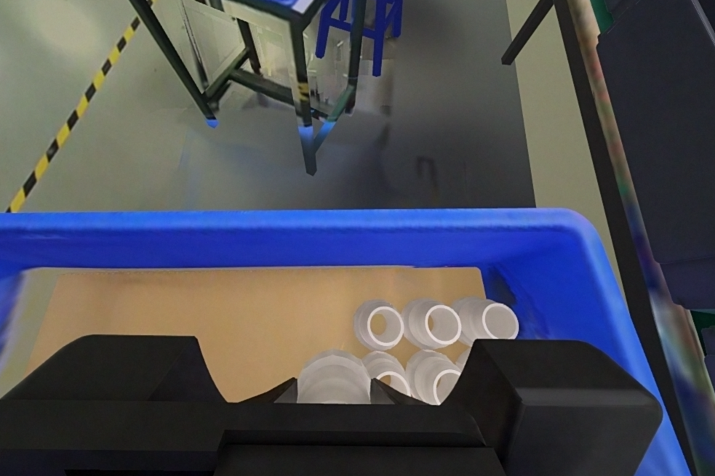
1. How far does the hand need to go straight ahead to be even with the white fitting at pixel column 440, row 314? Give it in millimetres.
101
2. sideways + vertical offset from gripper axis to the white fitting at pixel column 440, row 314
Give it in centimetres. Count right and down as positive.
(9.4, 4.0)
